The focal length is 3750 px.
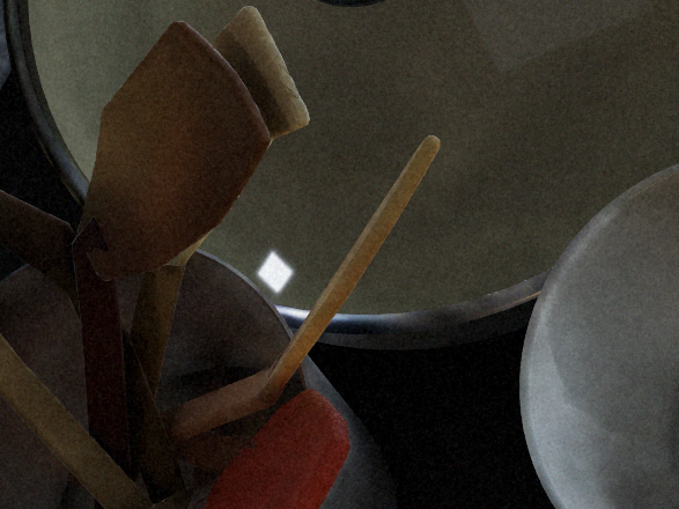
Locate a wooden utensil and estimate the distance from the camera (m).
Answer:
(0, 208), 1.178 m

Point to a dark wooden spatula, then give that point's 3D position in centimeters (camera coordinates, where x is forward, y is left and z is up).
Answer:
[185, 101], at (111.0, 4.6, 4.5)

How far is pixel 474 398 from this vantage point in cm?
132.0

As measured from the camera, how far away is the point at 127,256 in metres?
1.151

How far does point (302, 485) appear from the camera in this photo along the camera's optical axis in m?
1.091

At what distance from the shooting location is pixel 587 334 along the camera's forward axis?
4.106 ft

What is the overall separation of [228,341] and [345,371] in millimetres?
50

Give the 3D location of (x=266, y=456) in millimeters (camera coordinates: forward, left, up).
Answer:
(1143, 22, -62)

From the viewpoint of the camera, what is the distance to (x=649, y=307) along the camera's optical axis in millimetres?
1268

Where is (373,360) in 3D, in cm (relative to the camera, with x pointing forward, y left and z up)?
(133.2, -1.2, -3.8)

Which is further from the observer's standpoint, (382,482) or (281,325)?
(382,482)

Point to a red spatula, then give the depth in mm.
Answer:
[292, 478], 1104 mm

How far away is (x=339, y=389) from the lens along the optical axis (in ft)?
4.367

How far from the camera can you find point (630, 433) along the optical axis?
127.0 centimetres

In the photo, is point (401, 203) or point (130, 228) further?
point (130, 228)

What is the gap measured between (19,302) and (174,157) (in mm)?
118

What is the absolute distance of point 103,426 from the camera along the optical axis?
4.016 feet

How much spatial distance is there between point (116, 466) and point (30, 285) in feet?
0.223

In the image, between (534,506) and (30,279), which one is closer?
(30,279)

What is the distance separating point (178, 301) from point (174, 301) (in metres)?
0.059
